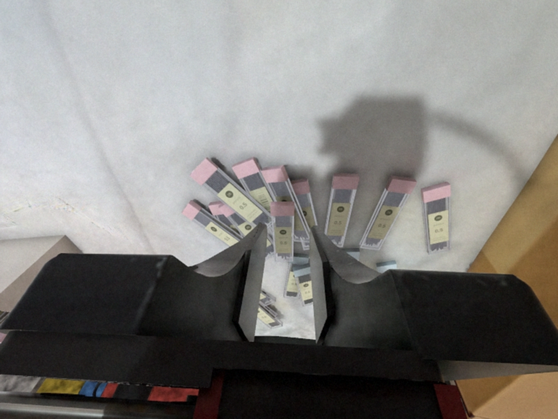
The range from the camera to the pink capped clear case at pixel (253, 173) is 17.5cm.
In the depth comparison of the spot at pixel (136, 389) and the spot at pixel (544, 165), the closer one is the spot at pixel (544, 165).
The distance from the camera to the spot at pixel (237, 198) is 18.1cm.
The spot at pixel (44, 383) lies at roughly 93.6cm from the camera.
The spot at pixel (257, 340) lies at roughly 126.7cm from the camera.
Along the camera's viewing axis, the spot at pixel (58, 235) is 24.1cm out.
In the real scene, the spot at pixel (556, 367) and the spot at pixel (44, 383) are separated by 148.2cm, point to point.
